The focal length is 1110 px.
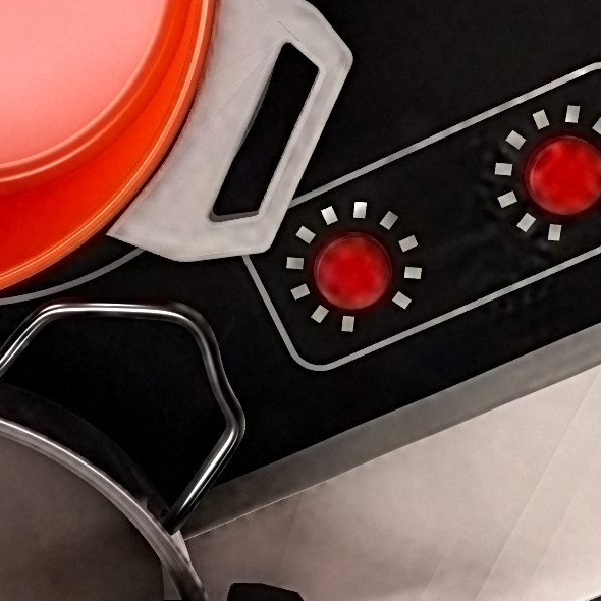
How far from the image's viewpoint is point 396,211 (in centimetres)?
17.7

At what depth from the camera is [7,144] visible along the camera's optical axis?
0.167 metres

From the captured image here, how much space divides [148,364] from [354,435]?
0.037 meters

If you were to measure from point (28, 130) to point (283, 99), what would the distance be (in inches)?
1.56

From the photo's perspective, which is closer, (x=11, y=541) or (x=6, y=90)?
(x=6, y=90)

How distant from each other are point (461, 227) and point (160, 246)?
0.061 meters

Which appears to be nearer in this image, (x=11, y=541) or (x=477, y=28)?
(x=477, y=28)

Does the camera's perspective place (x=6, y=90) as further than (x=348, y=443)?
No

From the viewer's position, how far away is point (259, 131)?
172 millimetres

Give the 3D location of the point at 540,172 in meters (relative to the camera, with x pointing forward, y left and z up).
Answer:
(0.173, -0.037, 0.020)

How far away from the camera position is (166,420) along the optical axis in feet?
0.611

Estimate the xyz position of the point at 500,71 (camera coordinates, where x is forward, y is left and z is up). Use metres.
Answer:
(0.171, -0.031, 0.035)

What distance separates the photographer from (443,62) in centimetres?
17.0

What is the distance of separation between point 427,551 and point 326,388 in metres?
0.038

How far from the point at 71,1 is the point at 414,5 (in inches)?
2.03

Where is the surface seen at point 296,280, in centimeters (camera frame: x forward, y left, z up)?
(18.0, 0.1, 0.3)

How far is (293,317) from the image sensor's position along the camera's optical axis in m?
0.182

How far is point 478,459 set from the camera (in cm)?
19.5

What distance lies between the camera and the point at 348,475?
19.5 centimetres

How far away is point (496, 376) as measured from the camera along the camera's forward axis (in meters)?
0.186

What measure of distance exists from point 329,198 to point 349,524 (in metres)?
0.060
